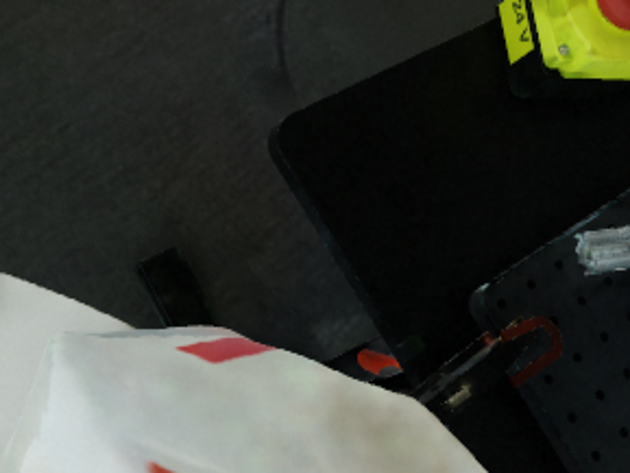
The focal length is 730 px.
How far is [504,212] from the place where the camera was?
49.4cm

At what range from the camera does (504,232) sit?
1.607ft

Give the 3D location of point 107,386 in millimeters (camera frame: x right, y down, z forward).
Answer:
(-76, 55, 255)

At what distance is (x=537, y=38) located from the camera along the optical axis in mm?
494

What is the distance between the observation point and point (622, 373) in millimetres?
467

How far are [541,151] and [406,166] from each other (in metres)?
0.103

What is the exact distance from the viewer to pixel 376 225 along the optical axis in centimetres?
45.5

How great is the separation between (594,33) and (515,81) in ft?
0.181

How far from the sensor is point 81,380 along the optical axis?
0.251m

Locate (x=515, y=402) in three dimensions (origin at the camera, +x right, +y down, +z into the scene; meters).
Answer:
(0.117, 0.100, 0.463)

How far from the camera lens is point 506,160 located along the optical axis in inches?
19.86

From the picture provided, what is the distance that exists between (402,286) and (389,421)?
0.490ft

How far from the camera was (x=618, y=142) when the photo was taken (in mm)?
544

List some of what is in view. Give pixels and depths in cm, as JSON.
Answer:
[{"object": "stop switch", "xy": [548, 46], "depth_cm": 48.6}]

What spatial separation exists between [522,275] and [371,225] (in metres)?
0.092
